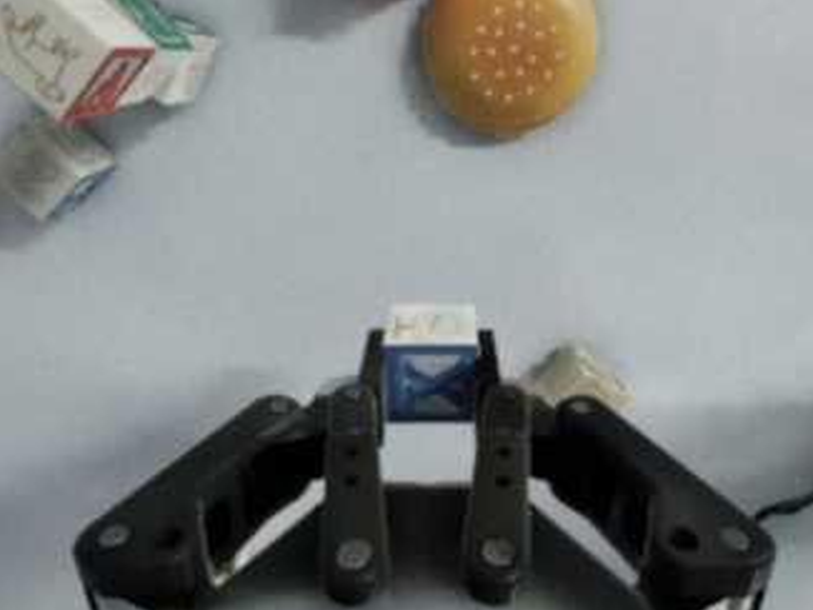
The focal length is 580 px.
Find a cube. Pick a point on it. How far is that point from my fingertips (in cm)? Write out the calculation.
Where the fingertips would meet: at (431, 355), depth ≈ 20.4 cm
Cube: at (434, 363), depth ≈ 18.2 cm
Ahead = object depth - fingertip depth = 18.2 - 20.4 = -2.2 cm
Right of the fingertips ≈ 0.1 cm
Down from the fingertips ≈ 0.0 cm
Straight-line distance = √(ahead² + right² + down²) = √((-2.2)² + 0.1² + 0.0²) = 2.2 cm
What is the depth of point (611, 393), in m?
0.279
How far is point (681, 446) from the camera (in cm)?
32.8
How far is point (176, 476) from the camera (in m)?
0.128
